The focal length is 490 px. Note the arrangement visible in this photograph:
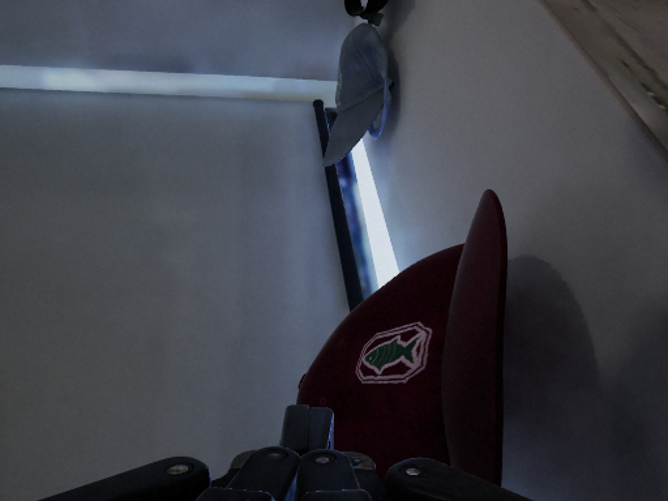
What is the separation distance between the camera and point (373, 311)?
0.322 m

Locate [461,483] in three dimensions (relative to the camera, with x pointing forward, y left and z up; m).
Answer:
(0.093, -0.024, -0.044)

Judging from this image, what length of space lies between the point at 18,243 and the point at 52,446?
306mm

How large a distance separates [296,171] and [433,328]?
61.1 centimetres

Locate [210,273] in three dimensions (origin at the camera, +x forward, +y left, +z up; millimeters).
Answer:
(658, 164, -30)

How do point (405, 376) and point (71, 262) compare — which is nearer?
point (405, 376)

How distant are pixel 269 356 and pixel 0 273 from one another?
361 millimetres

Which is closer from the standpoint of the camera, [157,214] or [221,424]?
[221,424]

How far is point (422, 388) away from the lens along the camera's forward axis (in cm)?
26.3

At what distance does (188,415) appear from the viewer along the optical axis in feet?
1.710

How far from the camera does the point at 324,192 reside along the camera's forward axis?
2.669 ft

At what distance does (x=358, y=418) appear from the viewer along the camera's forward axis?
28.8cm

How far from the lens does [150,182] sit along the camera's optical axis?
783 mm

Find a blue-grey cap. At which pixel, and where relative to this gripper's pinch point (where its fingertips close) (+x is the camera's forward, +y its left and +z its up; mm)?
[354, 76], offset (528, -35, 296)

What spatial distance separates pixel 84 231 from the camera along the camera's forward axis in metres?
0.691

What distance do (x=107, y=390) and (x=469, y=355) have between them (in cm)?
44.9

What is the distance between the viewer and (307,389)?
12.99 inches

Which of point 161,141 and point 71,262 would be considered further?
point 161,141
